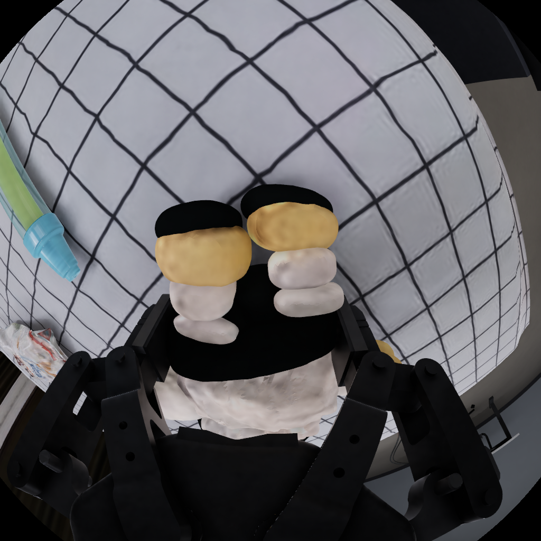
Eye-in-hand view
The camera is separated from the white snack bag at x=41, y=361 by 14.1 cm.
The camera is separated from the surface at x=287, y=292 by 8.5 cm.
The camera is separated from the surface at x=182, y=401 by 9.8 cm.
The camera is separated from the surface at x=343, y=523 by 2.3 cm.
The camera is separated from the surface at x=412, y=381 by 6.1 cm.
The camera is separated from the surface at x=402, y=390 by 6.0 cm.
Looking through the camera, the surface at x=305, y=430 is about 9.4 cm away.
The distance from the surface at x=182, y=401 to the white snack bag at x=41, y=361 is 19.2 cm.
